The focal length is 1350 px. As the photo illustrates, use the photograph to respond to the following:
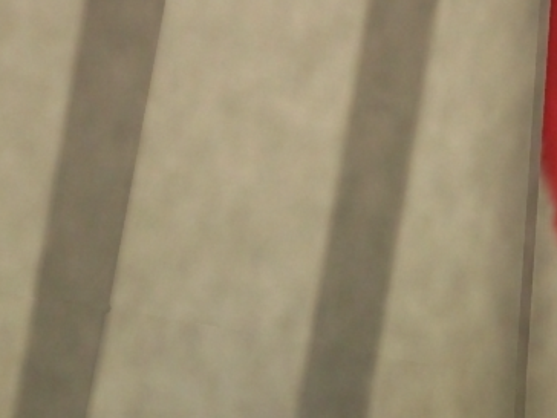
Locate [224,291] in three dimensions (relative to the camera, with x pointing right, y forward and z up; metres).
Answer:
(-0.005, 0.126, -0.008)

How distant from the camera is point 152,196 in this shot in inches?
5.03

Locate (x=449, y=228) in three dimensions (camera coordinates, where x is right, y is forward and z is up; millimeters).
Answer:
(16, 125, -2)

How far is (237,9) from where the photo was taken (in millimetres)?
128

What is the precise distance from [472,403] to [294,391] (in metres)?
0.017

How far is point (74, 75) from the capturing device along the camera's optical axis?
128mm

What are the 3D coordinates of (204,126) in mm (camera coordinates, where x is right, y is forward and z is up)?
(-7, 128, 8)

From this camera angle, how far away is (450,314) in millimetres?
124

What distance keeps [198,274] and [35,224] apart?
16mm

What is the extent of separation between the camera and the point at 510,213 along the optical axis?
0.125m

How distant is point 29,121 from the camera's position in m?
0.127

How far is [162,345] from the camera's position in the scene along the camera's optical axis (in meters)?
0.127

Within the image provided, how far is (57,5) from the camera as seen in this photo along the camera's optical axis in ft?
0.420

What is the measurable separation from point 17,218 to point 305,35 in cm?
3.2

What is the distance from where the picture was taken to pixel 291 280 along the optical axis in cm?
12.6
